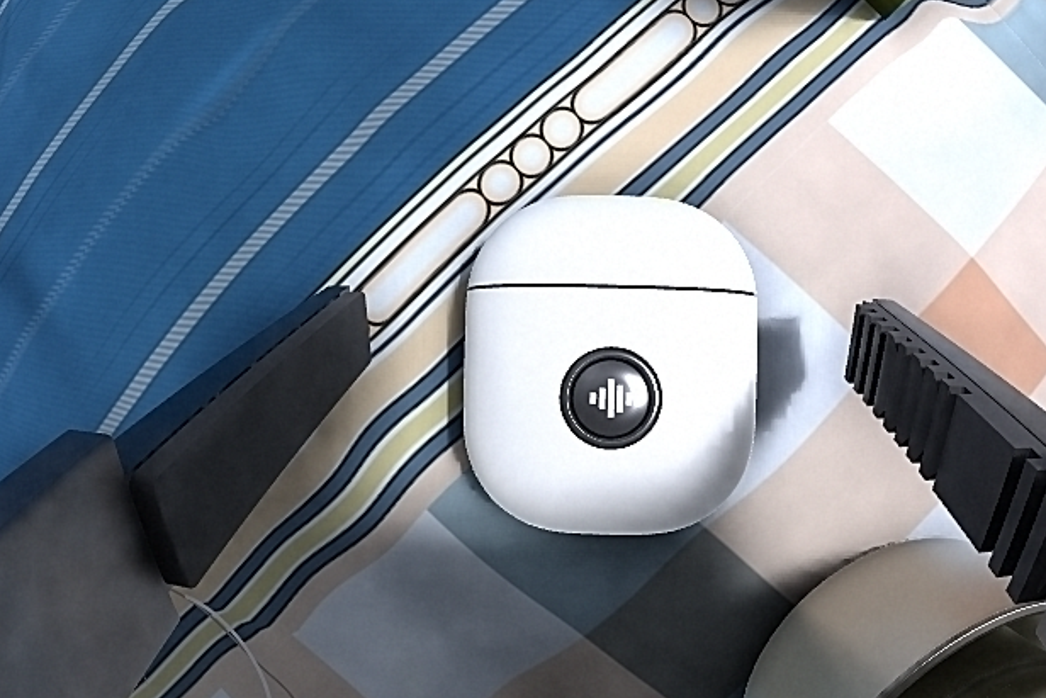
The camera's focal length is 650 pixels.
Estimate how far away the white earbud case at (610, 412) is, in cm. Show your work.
Actual size ≈ 5.3 cm
Edges: (610, 195), (610, 534)
Size in the image = 534 - 195 = 339 px
Depth = focal length × actual size / size in the image = 650 × 5.3 / 339 = 10.2 cm
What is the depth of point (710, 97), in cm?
11.7
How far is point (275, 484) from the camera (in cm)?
11.5
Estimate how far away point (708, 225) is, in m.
0.10
